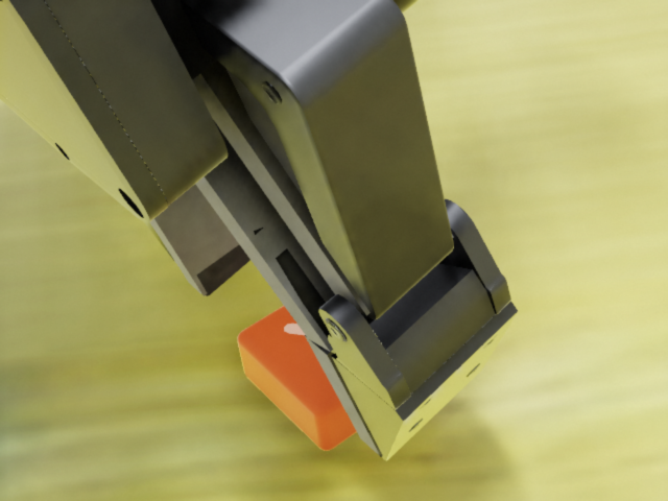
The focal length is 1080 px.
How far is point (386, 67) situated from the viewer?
0.410 feet

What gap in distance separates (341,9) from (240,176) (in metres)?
0.042

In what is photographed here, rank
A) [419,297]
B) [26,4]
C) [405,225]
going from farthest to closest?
[419,297], [405,225], [26,4]

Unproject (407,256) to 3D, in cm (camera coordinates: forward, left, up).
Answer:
(15.2, -1.0, -0.1)

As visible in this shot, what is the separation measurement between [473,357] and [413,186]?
4.2 centimetres

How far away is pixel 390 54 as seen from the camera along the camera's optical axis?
4.89 inches

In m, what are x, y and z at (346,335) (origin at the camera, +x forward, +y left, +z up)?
(0.157, -0.002, -0.012)

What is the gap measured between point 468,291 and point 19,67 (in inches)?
2.94

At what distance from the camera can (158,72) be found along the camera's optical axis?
11.8cm

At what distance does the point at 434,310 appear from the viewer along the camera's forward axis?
163 mm

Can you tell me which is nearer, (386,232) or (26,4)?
(26,4)

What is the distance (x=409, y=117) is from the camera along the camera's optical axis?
134 millimetres

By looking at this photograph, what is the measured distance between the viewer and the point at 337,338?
0.163 meters

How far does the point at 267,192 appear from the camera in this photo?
152 mm

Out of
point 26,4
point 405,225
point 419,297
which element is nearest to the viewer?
point 26,4

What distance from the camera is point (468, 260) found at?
0.538 feet

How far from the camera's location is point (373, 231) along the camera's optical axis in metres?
0.143

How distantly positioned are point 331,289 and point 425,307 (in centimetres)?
1.5

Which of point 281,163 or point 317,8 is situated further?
point 281,163

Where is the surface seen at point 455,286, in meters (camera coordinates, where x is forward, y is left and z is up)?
(0.164, -0.019, -0.005)

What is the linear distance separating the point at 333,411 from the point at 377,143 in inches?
3.86

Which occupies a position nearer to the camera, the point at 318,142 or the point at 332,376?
the point at 318,142
